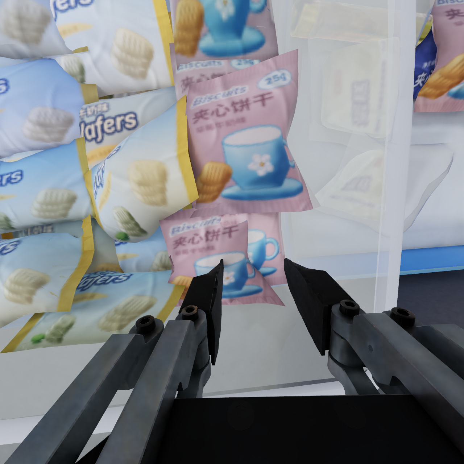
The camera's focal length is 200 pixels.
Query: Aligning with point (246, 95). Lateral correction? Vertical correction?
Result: left by 5 millimeters / up by 101 millimeters
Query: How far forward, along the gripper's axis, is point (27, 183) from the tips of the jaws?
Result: 23 millimeters
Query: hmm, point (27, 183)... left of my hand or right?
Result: left
